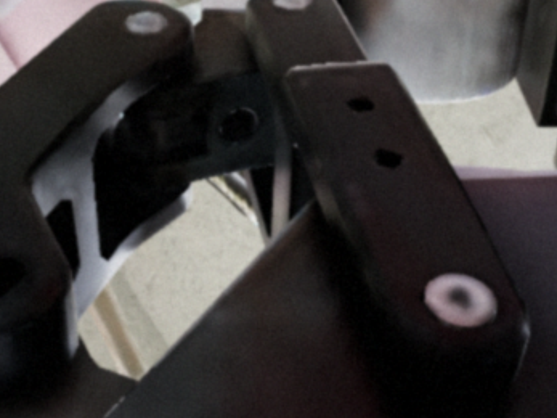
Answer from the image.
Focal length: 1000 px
Checking: how far is the spot at pixel [100, 320] from my camera right now? A rough figure will do. 60 centimeters
Depth to the spot at pixel [170, 388], please. A rough figure will do. 8 centimeters
What's the distance from my viewpoint to the spot at pixel [320, 145]? A rough figure will do. 9 centimeters
How far is the spot at pixel [302, 81] to the spot at pixel [100, 320]? A rough figure will do. 52 centimeters
